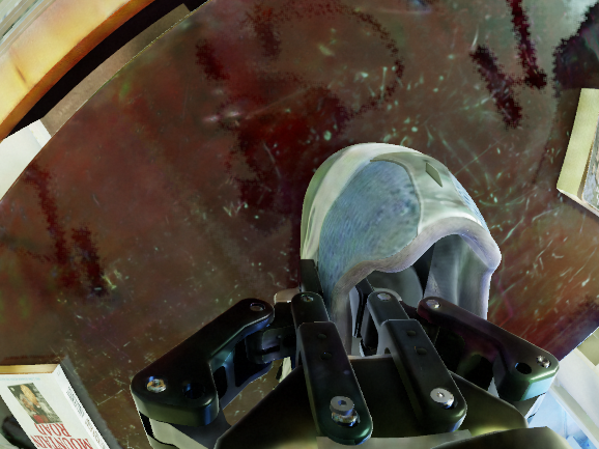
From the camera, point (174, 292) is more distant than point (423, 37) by four centimetres.
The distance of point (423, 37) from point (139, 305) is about thirty centimetres.
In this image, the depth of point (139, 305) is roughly twenty-seven centimetres.
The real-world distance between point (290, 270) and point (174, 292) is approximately nine centimetres.
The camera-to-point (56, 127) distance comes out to ninety-two centimetres.
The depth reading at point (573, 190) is twenty-four centimetres.
